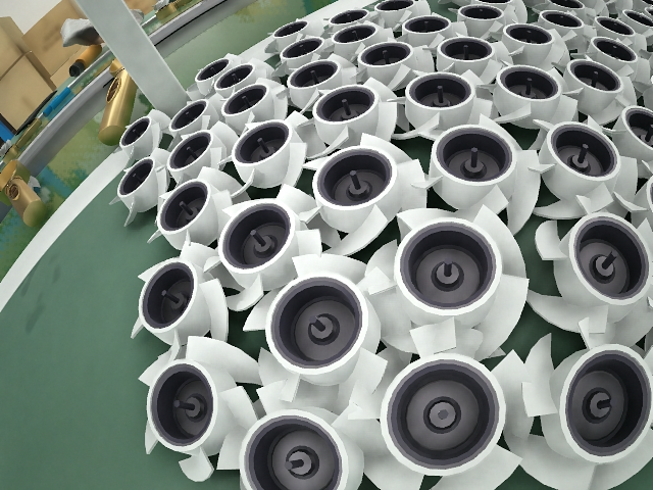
* **the surface at column 337, row 128 depth from viewpoint:** 4.3 inches
* **the white rotor at column 358, row 190 camera depth:** 3.8 inches
* **the surface at column 178, row 472 depth (from camera):** 3.1 inches
* **the surface at column 514, row 283 depth from viewpoint:** 2.6 inches
* **distance from camera to the surface at column 589, row 234:** 2.6 inches
* **the surface at column 453, row 155 observed depth:** 3.8 inches
* **estimated depth of the surface at column 164, row 382:** 3.1 inches
